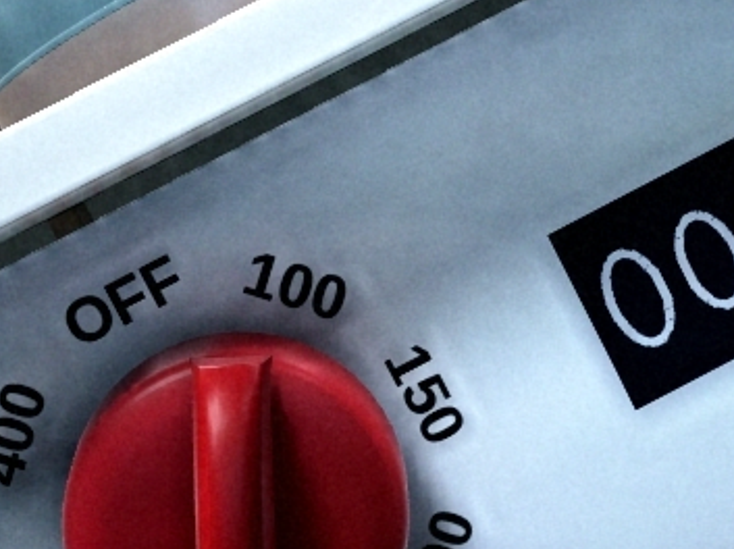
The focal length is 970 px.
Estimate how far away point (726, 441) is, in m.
0.117
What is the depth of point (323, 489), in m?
0.105
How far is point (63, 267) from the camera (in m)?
0.113
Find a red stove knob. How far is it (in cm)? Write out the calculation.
Position in the image: (277, 431)
Edges: (67, 483), (407, 483)
Size in the image = 407 − 67 = 340 px
Actual size ≈ 3.7 cm
Depth = focal length × actual size / size in the image = 970 × 3.7 / 340 = 10.6 cm
